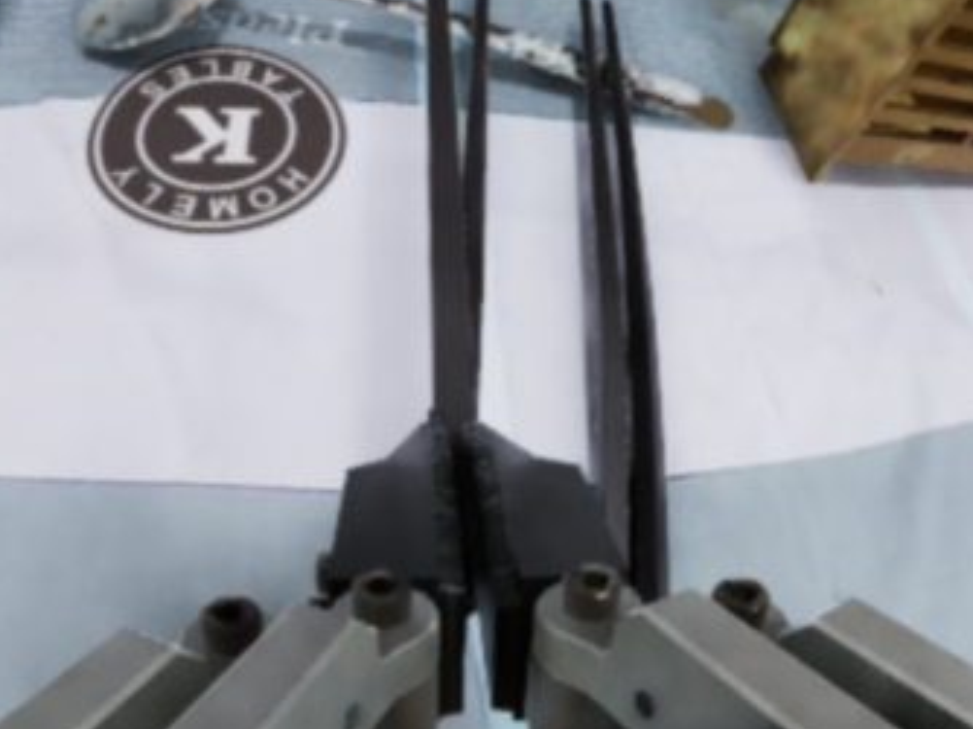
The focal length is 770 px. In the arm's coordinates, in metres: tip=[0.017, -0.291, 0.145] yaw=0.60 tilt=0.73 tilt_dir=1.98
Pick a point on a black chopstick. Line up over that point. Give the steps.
Black chopstick: pixel (607, 354)
Going straight down, the gripper lands at: (405, 503)
Gap right in the picture ≈ 0.054 m
Gap up in the picture ≈ 0.040 m
Picture right, in the arm's axes = (cos(yaw), sin(yaw)) = (cos(0.60), sin(0.60)) = (0.825, 0.565)
Picture up, in the arm's axes = (-sin(yaw), cos(yaw)) = (-0.565, 0.825)
Move = gap right × picture right + gap up × picture up = 0.054 × (0.825, 0.565) + 0.040 × (-0.565, 0.825) = (0.022, 0.064) m
New position = tip + move = (0.017, -0.291) + (0.022, 0.064) = (0.039, -0.227) m
Distance to move = √(0.022² + 0.064²) = 0.068 m
Already lined up (within 0.02 m)? 0.068 ≥ 0.02, so no
